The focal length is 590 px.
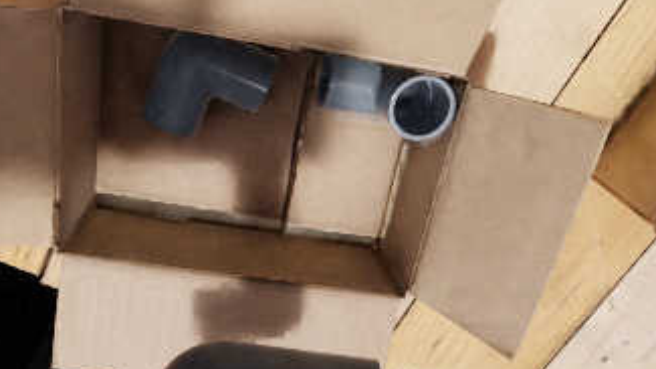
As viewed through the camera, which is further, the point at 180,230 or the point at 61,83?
the point at 180,230

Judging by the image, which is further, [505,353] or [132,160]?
[132,160]

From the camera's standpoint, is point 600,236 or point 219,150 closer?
point 219,150

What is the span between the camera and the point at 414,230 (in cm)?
26.8

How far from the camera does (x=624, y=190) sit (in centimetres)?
28.5

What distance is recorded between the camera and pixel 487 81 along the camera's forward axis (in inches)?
11.44

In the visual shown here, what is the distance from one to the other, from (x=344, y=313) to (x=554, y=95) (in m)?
0.144

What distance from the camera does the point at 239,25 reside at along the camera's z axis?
0.691 feet

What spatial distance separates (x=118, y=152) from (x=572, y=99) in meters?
0.219

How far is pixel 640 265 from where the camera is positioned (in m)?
0.345

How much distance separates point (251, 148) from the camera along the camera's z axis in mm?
282

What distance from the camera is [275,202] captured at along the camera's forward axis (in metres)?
0.296

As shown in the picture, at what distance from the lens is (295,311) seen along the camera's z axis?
0.858ft

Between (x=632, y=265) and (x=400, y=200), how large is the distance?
0.145m

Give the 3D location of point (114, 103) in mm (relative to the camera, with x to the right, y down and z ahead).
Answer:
(-99, -38, 266)

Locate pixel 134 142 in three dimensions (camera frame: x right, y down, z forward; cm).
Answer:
(-9.2, -2.0, 27.4)

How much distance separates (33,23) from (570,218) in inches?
7.82
